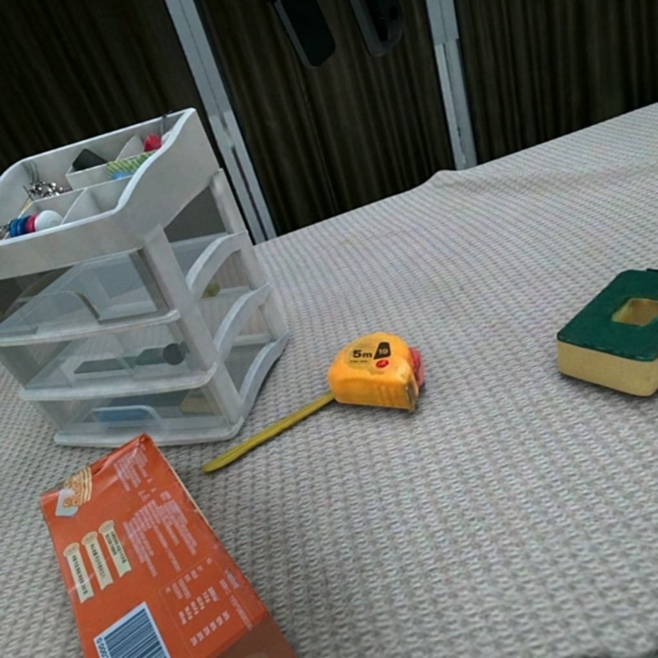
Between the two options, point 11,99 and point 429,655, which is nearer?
point 429,655

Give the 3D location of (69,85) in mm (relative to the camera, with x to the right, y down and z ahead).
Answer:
(-482, -451, 1033)

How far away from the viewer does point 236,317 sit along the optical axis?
495mm

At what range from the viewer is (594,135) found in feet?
2.757

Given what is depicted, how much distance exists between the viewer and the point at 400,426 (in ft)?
1.403

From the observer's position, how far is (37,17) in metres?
0.975

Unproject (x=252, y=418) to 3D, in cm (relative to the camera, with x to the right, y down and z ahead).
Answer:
(-6.8, 8.0, 49.4)

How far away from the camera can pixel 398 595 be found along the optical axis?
0.312 meters

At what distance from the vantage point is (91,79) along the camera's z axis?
1.043 metres

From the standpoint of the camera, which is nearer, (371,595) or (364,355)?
(371,595)

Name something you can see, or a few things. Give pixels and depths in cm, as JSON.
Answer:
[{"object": "yellow tape measure", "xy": [375, 367], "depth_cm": 44.7}]

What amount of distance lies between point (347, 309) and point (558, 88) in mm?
816

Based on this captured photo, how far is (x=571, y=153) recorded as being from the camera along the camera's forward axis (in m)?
0.802

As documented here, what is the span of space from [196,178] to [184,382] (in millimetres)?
168

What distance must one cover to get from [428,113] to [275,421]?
3.448ft

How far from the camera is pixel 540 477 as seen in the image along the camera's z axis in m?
0.350

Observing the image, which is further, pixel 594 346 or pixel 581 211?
pixel 581 211

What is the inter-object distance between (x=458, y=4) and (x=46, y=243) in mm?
1108
